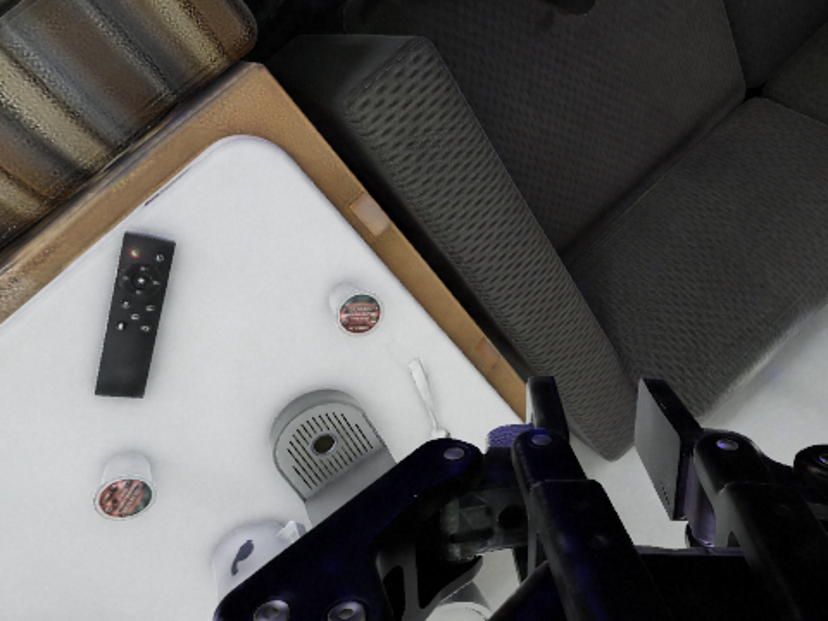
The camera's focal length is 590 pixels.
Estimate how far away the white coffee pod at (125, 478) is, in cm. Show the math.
Real size ≈ 6.0 cm
Opposite edges: (125, 454), (125, 520)
Apparent size = 520 − 454 = 66 px
Depth = focal length × real size / apparent size = 590 × 6.0 / 66 = 53.6 cm
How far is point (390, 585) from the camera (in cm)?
10.1
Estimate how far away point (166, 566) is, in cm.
62.8
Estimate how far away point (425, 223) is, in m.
0.702
